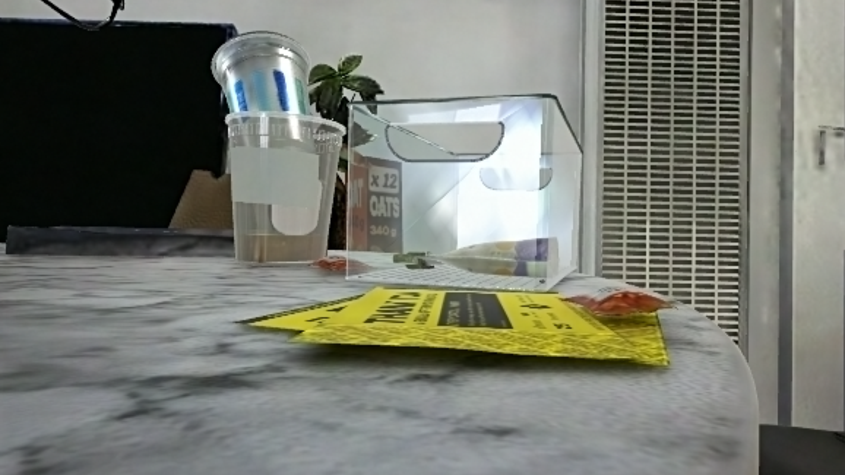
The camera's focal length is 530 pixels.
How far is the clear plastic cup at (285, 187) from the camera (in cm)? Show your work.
True span ≈ 14.1 cm
Opposite edges: (285, 112), (285, 266)
Span in pixels = 266 - 112 = 154 px
Distance = focal length · true span / span in pixels = 530 · 14.1 / 154 = 48.5 cm
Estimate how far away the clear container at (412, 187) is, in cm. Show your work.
True span ≈ 12.6 cm
Opposite edges: (463, 287), (465, 96)
Span in pixels = √((465 - 463)² + (287 - 96)²) = 191 px
Distance = focal length · true span / span in pixels = 530 · 12.6 / 191 = 35.0 cm
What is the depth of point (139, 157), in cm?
113.6
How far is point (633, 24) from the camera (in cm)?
127.5
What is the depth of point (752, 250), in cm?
139.9
